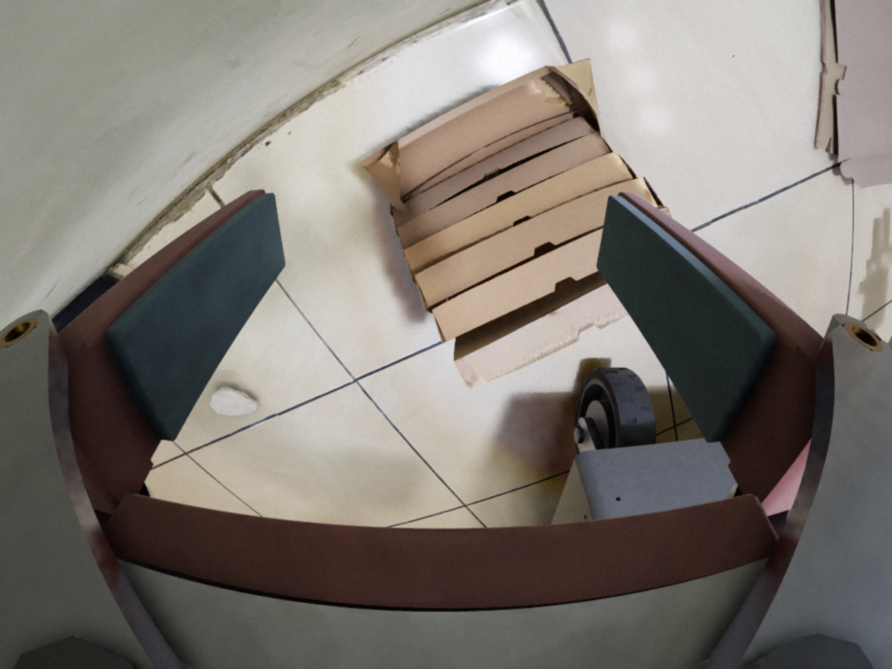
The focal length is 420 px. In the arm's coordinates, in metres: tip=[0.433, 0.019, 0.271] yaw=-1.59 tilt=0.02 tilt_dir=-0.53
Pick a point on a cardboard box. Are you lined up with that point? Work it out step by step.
Cardboard box: pixel (472, 265)
Where the gripper would land: (438, 129)
Gap right in the picture ≈ 0.024 m
Gap up in the picture ≈ -0.084 m
Picture right, in the arm's axes = (cos(yaw), sin(yaw)) = (cos(-1.59), sin(-1.59)) = (-0.019, -1.000)
Picture up, in the arm's axes = (-sin(yaw), cos(yaw)) = (1.000, -0.019)
Move = gap right * picture right + gap up * picture up = 0.024 * (-0.019, -1.000) + (-0.084) * (1.000, -0.019) = (-0.084, -0.022) m
Target = tip + move = (0.433, 0.019) + (-0.084, -0.022) = (0.349, -0.003) m
Distance to move = sqrt((-0.084)^2 + (-0.022)^2) = 0.087 m
Lined up (within 0.02 m)? 0.087 >= 0.02, so no
